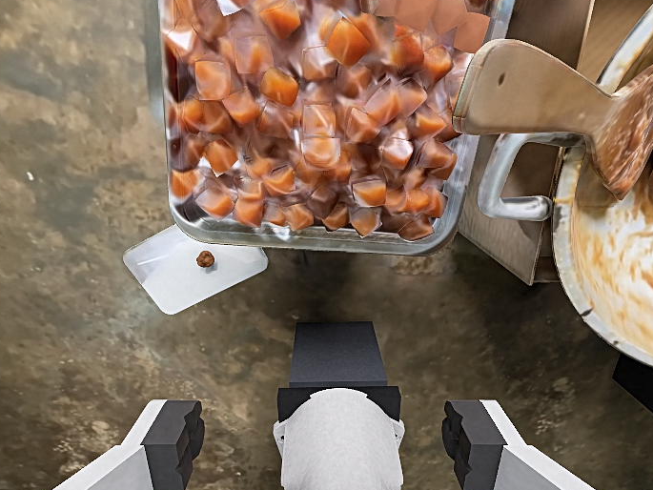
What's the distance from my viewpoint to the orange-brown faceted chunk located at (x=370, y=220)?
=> Around 10.9 inches.
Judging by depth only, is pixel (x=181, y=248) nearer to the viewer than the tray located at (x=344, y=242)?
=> No.
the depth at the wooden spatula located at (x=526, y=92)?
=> Around 5.9 inches.
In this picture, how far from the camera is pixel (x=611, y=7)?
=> Around 11.9 inches.
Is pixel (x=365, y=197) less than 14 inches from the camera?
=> Yes.
